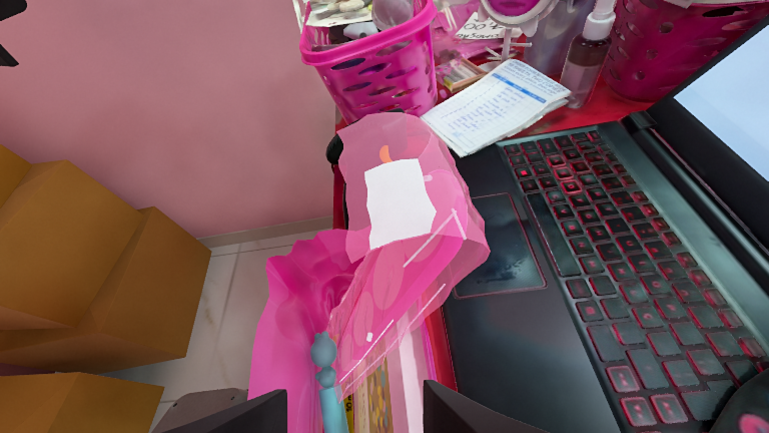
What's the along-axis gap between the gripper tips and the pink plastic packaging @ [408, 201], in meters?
0.008
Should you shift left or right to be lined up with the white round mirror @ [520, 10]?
right
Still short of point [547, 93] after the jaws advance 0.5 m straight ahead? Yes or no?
no
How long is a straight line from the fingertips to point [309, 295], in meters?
0.145
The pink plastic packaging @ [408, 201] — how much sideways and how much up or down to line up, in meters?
right 0.015 and up 0.056
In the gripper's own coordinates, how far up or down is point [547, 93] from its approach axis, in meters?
up 0.195
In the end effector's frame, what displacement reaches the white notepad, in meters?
right 0.143, up 0.180 and forward 0.302
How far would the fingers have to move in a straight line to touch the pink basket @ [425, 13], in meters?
0.353
